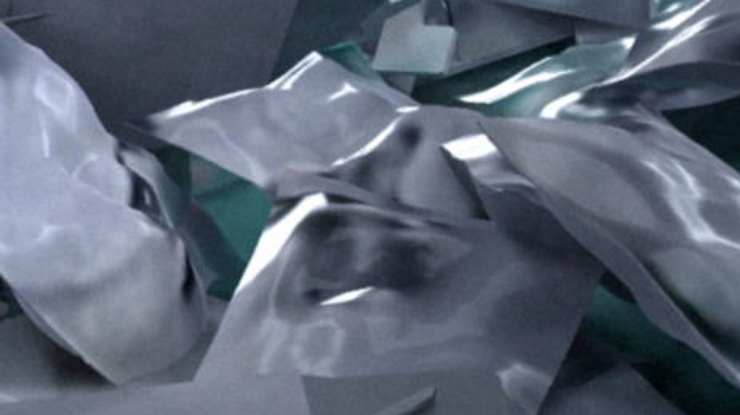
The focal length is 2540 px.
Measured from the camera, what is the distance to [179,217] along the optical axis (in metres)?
0.374

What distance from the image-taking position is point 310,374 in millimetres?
308

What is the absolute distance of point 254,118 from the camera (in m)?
0.363

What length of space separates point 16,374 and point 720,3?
0.114 metres

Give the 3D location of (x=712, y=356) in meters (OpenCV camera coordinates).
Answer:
(0.037, 0.016, 0.276)

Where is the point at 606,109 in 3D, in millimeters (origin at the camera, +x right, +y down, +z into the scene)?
(38, -16, 411)

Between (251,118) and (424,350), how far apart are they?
63mm

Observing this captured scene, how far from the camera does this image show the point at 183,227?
14.79 inches

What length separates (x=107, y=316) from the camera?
325 millimetres

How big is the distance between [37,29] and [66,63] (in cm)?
1.1

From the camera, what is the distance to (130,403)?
11.72 inches

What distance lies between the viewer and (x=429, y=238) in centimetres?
32.5

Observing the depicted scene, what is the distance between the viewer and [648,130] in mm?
310

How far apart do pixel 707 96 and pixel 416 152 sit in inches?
3.10

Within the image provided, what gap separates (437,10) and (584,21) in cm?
3.0

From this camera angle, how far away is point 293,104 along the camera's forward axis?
37.0 centimetres

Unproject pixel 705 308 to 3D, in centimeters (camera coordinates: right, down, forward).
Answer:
(3.6, 1.1, 27.6)
